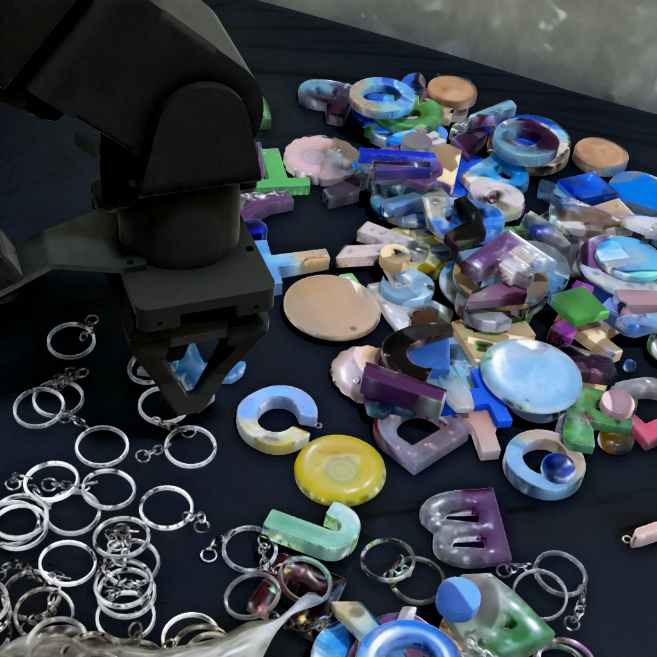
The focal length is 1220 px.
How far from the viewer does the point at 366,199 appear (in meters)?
0.829

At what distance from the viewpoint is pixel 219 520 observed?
620 millimetres

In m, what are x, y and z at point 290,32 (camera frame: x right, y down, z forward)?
(-0.031, -0.238, 0.981)

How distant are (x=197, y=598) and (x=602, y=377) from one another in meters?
0.271

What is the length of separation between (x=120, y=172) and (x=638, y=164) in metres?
0.483

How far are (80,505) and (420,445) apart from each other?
182 millimetres

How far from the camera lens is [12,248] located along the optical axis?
0.559 metres

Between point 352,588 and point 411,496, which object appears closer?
point 352,588

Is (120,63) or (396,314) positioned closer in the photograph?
(120,63)

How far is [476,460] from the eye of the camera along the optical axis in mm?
666

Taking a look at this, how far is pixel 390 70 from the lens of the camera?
37.51 inches

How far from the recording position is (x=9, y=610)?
56.3 cm

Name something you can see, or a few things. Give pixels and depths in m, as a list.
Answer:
- pale blue disc charm (536, 390): 0.677 m

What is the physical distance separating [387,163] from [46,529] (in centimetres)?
33.3

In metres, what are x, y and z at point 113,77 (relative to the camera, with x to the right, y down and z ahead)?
(-0.085, -0.099, 0.480)

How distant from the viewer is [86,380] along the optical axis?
68.2cm

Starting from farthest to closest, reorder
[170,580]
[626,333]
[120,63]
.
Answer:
1. [626,333]
2. [170,580]
3. [120,63]

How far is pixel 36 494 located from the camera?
0.616 meters
